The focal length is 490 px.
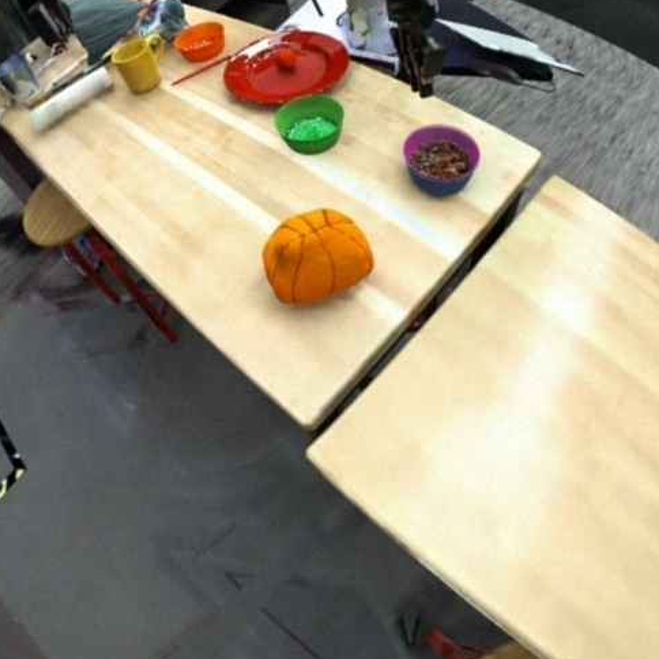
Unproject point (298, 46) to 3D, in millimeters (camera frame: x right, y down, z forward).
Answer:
(-62, -605, 919)

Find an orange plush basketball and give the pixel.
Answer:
(326, 249)

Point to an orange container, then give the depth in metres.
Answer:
(198,44), 0.982 metres

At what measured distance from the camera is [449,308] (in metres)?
0.65

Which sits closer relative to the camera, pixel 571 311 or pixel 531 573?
pixel 531 573

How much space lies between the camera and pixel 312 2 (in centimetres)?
132.1

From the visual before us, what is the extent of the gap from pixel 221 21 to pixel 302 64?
1.118 ft

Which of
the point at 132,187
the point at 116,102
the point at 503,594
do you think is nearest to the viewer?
the point at 503,594

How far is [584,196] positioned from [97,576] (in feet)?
5.89

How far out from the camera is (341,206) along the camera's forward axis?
2.412 feet

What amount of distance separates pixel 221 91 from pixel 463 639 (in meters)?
1.59

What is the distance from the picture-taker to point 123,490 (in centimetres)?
155.0

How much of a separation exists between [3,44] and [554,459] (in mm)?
2012

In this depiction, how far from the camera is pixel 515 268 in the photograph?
65.9cm

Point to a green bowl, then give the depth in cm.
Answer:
[298, 130], 81.3 cm

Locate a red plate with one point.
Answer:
(248,82)

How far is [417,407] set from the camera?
0.59m

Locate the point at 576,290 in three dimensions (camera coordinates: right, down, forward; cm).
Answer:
(35.5, -5.2, 63.4)

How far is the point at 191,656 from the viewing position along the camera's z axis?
1.29 metres

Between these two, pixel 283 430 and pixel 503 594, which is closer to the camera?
pixel 503 594

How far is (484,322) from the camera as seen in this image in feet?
2.07
